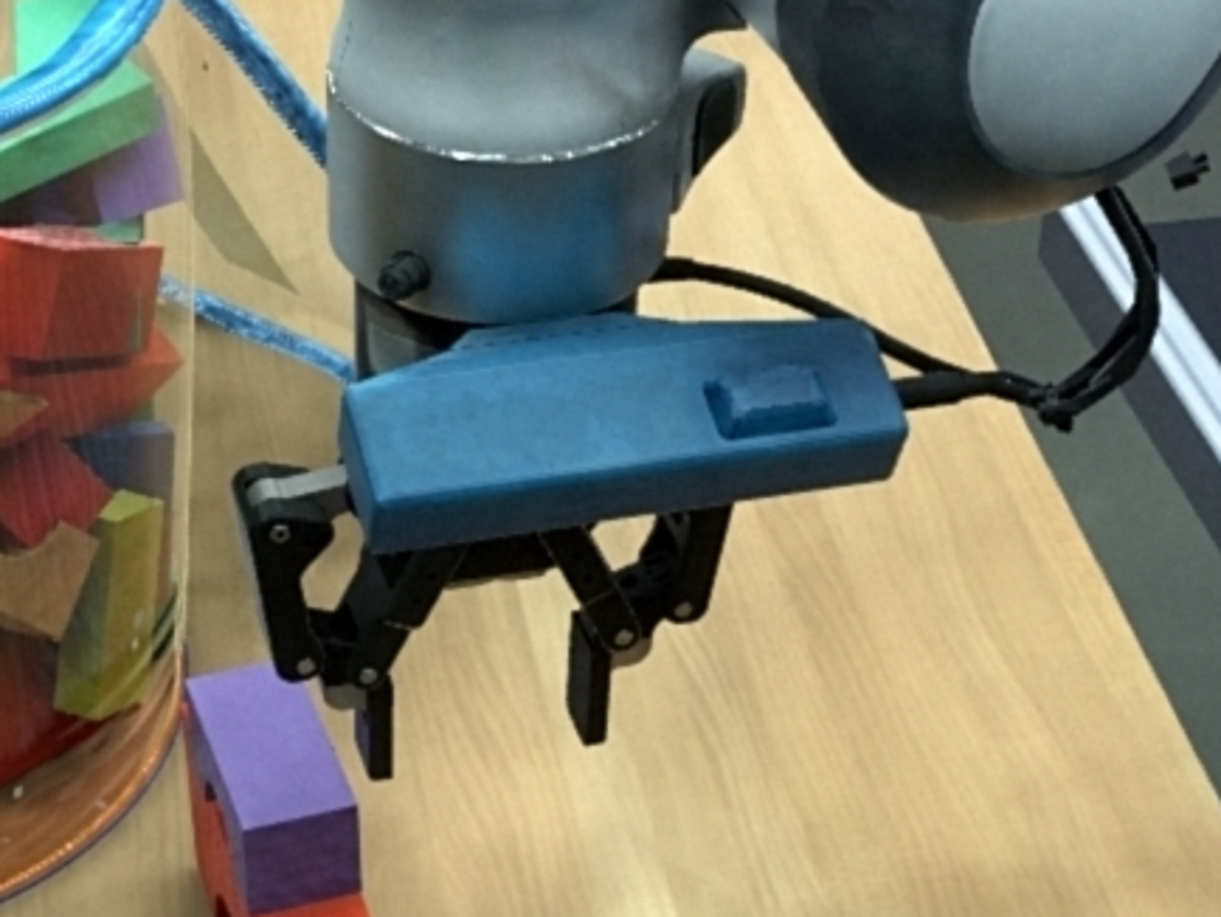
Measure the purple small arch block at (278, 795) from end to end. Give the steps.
Real size ~ 8.3 cm
Edges: (231, 670), (319, 902)
Size in the image = sqrt((319 - 231)**2 + (902 - 670)**2) = 248 px
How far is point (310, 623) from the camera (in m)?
0.791
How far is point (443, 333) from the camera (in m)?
0.705
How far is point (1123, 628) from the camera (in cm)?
109.1
